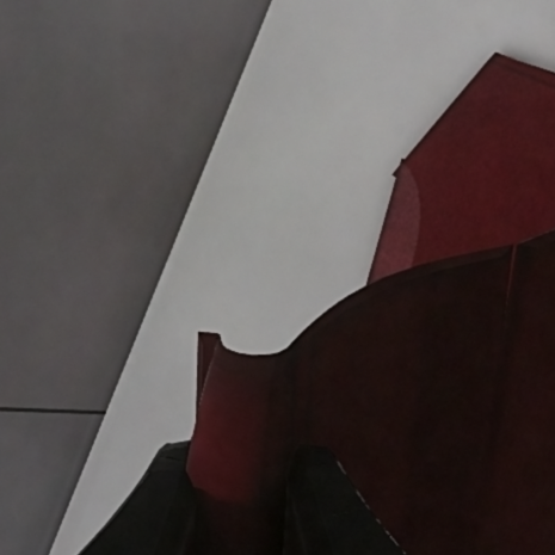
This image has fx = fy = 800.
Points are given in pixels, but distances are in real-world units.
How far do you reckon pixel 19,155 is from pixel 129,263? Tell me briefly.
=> Roughly 13.1 cm.
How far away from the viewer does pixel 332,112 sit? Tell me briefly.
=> Its depth is about 52.2 cm.
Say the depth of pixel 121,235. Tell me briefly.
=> It's roughly 57.9 cm from the lens.
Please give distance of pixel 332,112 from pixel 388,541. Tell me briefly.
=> About 45.2 cm.
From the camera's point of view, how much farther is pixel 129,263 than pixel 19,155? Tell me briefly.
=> 9.8 cm farther.
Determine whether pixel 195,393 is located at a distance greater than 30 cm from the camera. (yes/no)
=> Yes.
